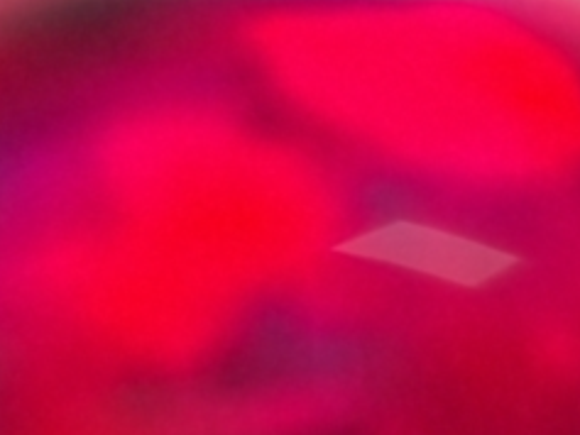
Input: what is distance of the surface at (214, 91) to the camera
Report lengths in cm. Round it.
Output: 7 cm
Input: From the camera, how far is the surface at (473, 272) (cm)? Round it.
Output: 7 cm
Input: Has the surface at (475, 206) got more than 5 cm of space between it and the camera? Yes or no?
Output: Yes
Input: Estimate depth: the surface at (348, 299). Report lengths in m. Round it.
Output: 0.07 m
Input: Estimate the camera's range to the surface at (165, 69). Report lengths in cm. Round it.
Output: 7 cm
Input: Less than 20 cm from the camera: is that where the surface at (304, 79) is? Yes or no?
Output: Yes
